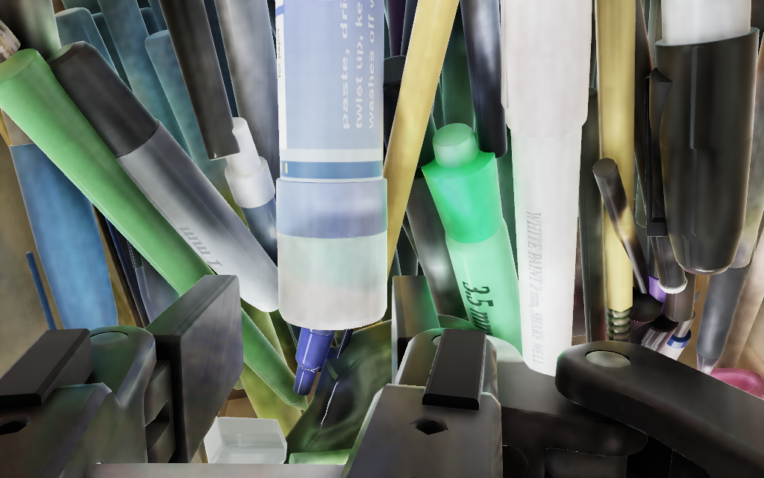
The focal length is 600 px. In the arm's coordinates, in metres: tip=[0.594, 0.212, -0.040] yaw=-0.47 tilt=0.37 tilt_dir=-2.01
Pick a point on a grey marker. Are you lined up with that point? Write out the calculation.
Grey marker: at (204, 231)
Spot straight below the gripper: (325, 254)
Gap right in the image ≈ -0.024 m
Gap up in the image ≈ 0.014 m
Image right, in the arm's axes = (cos(yaw), sin(yaw)) = (cos(-0.47), sin(-0.47)) = (0.892, -0.453)
Image up, in the arm's axes = (-sin(yaw), cos(yaw)) = (0.453, 0.892)
Move = gap right × image right + gap up × image up = -0.024 × (0.892, -0.453) + 0.014 × (0.453, 0.892) = (-0.015, 0.023) m
New position = tip + move = (0.594, 0.212) + (-0.015, 0.023) = (0.579, 0.235) m
Distance to move = √((-0.015)² + 0.023²) = 0.027 m
Lined up (within 0.02 m)? 0.027 ≥ 0.02, so no
